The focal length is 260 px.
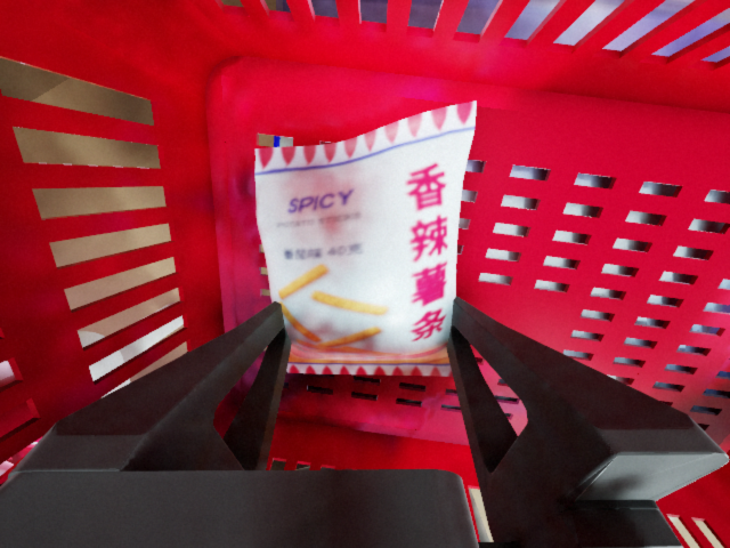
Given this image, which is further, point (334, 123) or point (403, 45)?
point (334, 123)

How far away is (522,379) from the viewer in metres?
0.062

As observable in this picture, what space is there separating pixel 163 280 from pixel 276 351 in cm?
5.0

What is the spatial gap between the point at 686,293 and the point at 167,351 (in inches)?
8.85

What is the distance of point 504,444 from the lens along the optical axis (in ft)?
0.283

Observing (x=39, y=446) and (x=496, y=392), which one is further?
(x=496, y=392)

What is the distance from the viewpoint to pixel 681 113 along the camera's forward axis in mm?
94

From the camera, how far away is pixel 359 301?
0.089 meters

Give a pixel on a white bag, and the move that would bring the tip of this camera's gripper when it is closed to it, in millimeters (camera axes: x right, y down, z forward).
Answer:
(364, 223), offset (-2, -32, -28)

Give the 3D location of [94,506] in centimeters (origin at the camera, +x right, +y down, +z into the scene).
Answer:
(-3.8, 3.2, 3.7)

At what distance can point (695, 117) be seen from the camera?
0.309 ft

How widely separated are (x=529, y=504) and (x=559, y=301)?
89 mm

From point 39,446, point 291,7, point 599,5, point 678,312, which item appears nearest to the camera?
point 39,446

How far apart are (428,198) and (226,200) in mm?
86

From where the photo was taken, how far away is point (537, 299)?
12.2 cm

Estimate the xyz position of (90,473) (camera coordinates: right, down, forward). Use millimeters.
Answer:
(-41, 30, 39)

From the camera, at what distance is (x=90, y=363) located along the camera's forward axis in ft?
0.263

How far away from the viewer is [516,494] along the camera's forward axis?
6.7 cm
